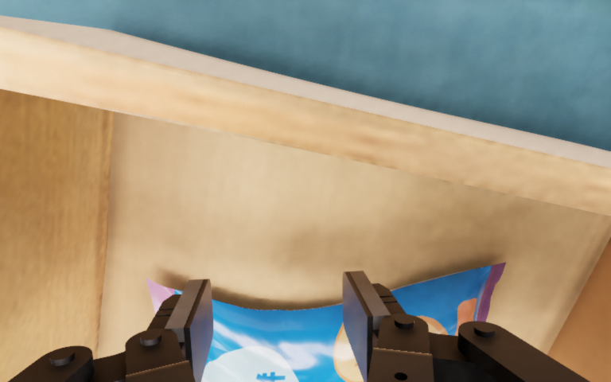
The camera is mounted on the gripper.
What's the camera's distance to the spot at (301,348)?

The camera is 8.1 inches from the spot at (301,348).

What's the camera's distance to the spot at (103,332)?

The camera is 8.8 inches from the spot at (103,332).

What's the camera's distance to the spot at (192,17)?

The camera is 6.8 inches from the spot at (192,17).

What's the camera's distance to the spot at (416,321)?

The camera is 4.5 inches from the spot at (416,321).

